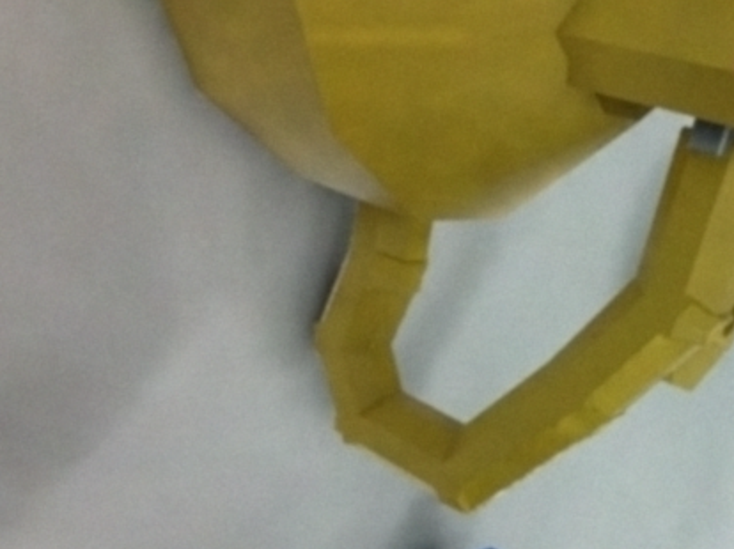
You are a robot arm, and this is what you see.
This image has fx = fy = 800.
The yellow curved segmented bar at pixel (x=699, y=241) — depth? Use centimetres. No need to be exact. The depth is 8 centimetres.
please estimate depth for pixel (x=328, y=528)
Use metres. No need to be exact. That's 0.16 metres.
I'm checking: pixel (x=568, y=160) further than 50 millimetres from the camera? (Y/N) Y
